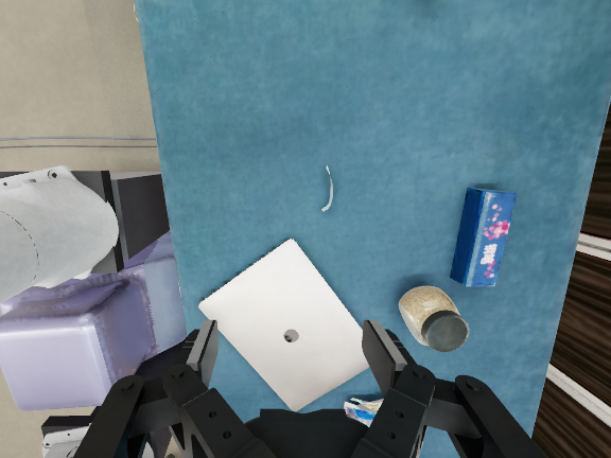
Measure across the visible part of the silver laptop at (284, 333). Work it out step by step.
Real size ≈ 21.1 cm
Edge pixels: (248, 362), (336, 295)
Size in the image = √((336 - 248)² + (362 - 295)²) = 111 px
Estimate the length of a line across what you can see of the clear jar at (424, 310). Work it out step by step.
Real size ≈ 8.6 cm
Edge pixels: (408, 327), (444, 291)
Size in the image = √((444 - 408)² + (327 - 291)²) = 51 px
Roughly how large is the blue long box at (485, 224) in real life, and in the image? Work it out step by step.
Real size ≈ 16.1 cm
Edge pixels: (473, 286), (492, 189)
Size in the image = √((492 - 473)² + (286 - 189)²) = 99 px
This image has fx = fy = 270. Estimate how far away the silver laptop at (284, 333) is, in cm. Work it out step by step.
Distance from the camera = focal length × real size / size in the image = 270 × 21.1 / 111 = 51.3 cm
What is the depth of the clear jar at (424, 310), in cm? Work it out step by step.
Distance from the camera = focal length × real size / size in the image = 270 × 8.6 / 51 = 45.5 cm
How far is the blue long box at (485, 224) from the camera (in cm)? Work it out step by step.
Distance from the camera = focal length × real size / size in the image = 270 × 16.1 / 99 = 43.9 cm
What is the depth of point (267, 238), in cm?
46.5
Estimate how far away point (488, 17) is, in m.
0.39
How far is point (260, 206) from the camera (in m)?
0.45
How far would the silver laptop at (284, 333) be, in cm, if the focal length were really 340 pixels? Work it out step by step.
Distance from the camera = focal length × real size / size in the image = 340 × 21.1 / 111 = 64.6 cm
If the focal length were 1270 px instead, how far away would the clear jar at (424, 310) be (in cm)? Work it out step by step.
Distance from the camera = focal length × real size / size in the image = 1270 × 8.6 / 51 = 214.2 cm
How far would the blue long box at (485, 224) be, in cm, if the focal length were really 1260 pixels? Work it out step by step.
Distance from the camera = focal length × real size / size in the image = 1260 × 16.1 / 99 = 204.9 cm
